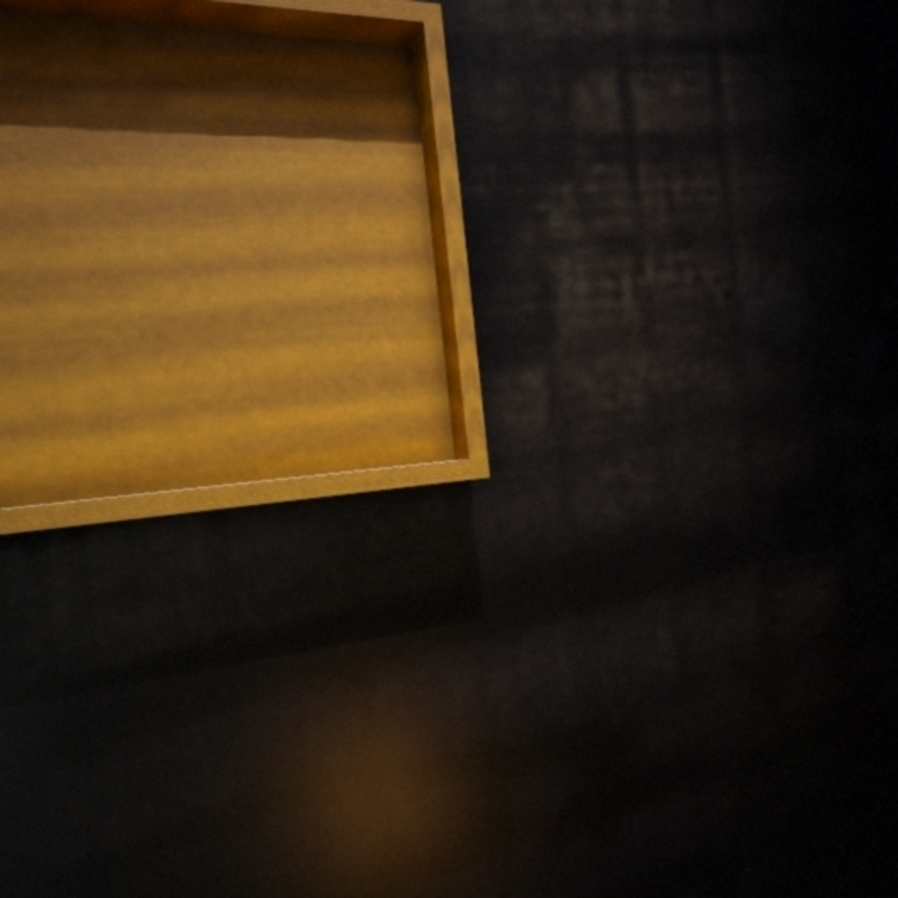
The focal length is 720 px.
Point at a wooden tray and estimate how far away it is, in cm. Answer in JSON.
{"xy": [455, 343], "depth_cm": 28.5}
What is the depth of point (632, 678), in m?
0.33
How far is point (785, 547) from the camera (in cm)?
36.2
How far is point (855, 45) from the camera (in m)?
0.39
